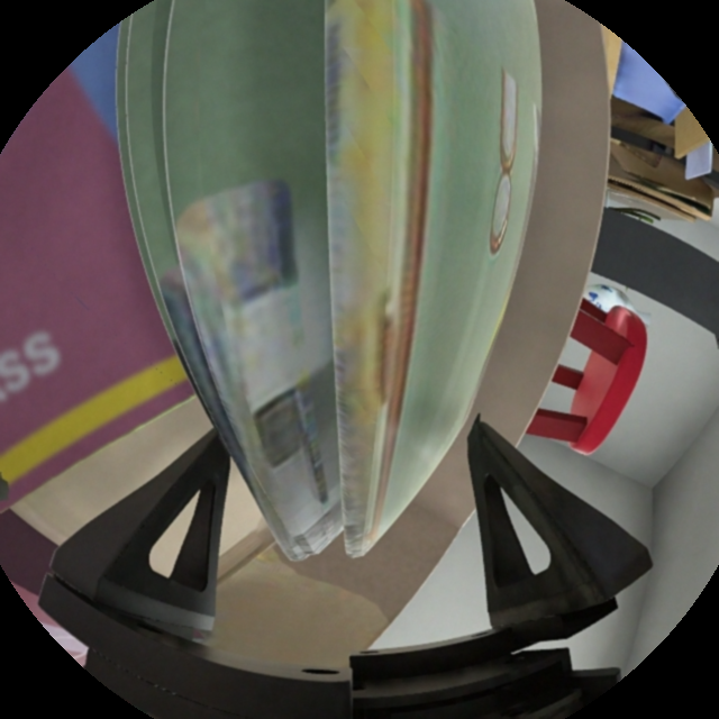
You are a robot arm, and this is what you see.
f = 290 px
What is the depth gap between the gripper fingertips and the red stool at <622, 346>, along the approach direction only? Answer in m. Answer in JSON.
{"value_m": 0.164}
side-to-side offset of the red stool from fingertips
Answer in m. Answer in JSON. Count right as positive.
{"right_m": 0.369}
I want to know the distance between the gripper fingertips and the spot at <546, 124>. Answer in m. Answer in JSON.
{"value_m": 0.141}
